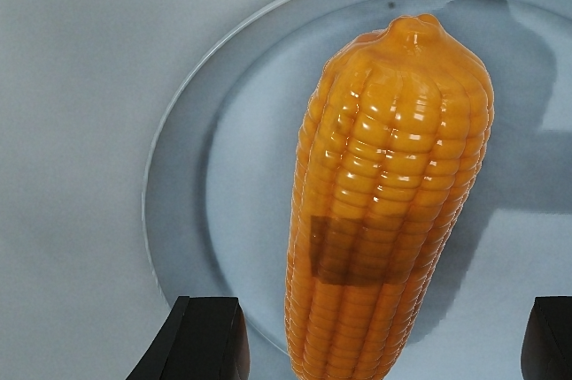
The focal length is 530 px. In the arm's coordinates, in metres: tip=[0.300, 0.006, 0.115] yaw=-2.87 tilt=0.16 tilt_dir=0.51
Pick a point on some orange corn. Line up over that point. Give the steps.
Orange corn: pixel (356, 287)
Spot straight below the gripper: (391, 260)
Offset right in the image ≈ -0.009 m
Offset up in the image ≈ -0.009 m
Image right, in the arm's axes = (cos(yaw), sin(yaw)) = (cos(-2.87), sin(-2.87)) = (-0.963, -0.268)
Image up, in the arm's axes = (-sin(yaw), cos(yaw)) = (0.268, -0.963)
Move = offset right × image right + offset up × image up = -0.009 × (-0.963, -0.268) + (-0.009) × (0.268, -0.963) = (0.006, 0.011) m
Goal = tip + move = (0.300, 0.006) + (0.006, 0.011) = (0.306, 0.017) m
Distance to move = √(0.006² + 0.011²) = 0.013 m
Lined up to begin with (within 0.02 m)? 0.013 < 0.02, so yes
